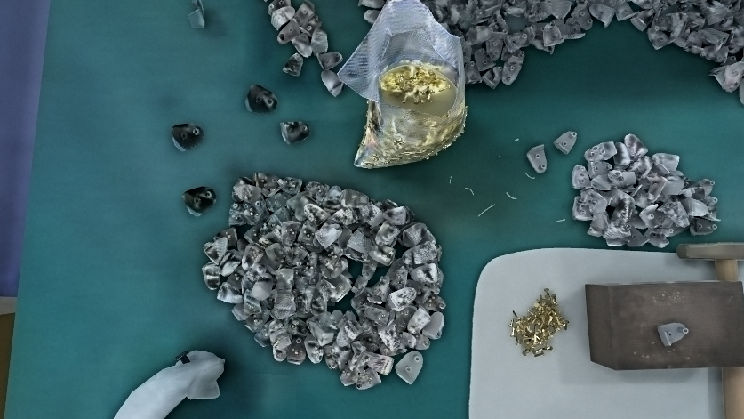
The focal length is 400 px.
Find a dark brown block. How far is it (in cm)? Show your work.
Location: (640, 343)
Endpoints: (667, 281), (669, 369)
Size in the image = sqrt((669 - 667)**2 + (369 - 281)**2) = 88 px
Actual size ~ 8.0 cm
Distance from the camera = focal length * actual size / size in the image = 400 * 8.0 / 88 = 36.4 cm
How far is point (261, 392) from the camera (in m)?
0.405
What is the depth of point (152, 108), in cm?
43.3
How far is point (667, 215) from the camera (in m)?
0.412
